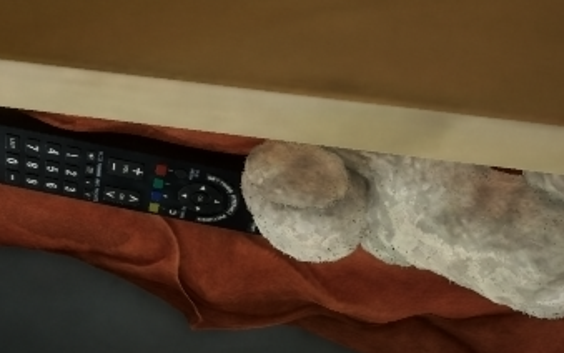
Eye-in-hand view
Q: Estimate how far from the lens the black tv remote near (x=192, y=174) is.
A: Approximately 46.2 cm.
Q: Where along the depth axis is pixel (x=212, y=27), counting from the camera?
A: The camera is 28.0 cm from pixel (x=212, y=27).
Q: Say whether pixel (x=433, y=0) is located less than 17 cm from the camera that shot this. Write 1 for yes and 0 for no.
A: 0
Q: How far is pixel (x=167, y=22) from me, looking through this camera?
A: Estimated at 27.9 cm.
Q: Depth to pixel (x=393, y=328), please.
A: It's roughly 57.1 cm from the lens.
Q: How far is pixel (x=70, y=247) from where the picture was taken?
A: The depth is 53.8 cm.
